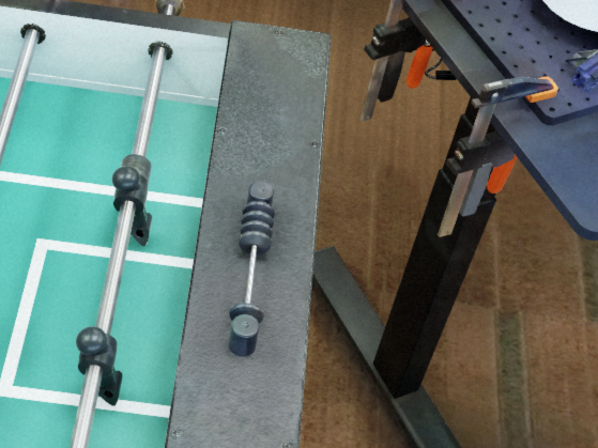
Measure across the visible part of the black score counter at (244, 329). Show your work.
Real size ≈ 3.9 cm
Endpoints: (240, 355), (247, 315)
Size in pixels = sqrt((247 - 240)^2 + (355 - 315)^2) = 41 px
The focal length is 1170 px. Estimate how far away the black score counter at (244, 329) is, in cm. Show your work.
Depth = focal length * real size / size in pixels = 1170 * 3.9 / 41 = 111.3 cm
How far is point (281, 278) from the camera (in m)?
1.139
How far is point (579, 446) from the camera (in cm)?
206.9
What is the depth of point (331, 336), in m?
2.151
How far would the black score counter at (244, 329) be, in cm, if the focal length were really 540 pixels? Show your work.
Depth = focal length * real size / size in pixels = 540 * 3.9 / 41 = 51.4 cm
